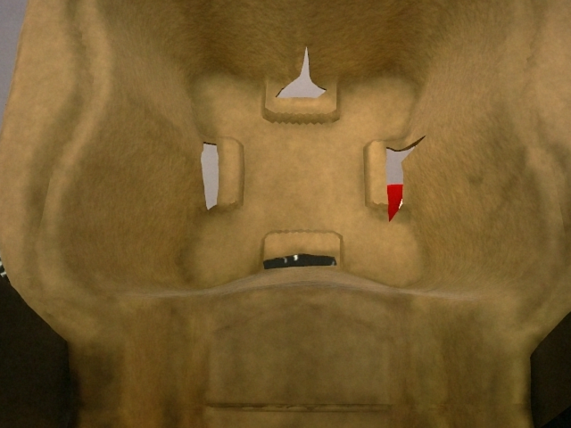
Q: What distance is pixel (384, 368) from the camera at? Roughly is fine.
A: 0.09 m
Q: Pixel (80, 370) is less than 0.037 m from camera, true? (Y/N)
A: N
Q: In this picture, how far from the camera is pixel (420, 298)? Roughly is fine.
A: 0.11 m
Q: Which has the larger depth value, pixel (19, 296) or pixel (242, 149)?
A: pixel (242, 149)
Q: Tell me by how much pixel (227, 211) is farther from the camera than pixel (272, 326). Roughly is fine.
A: 0.05 m
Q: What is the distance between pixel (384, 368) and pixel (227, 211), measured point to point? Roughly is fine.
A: 0.06 m
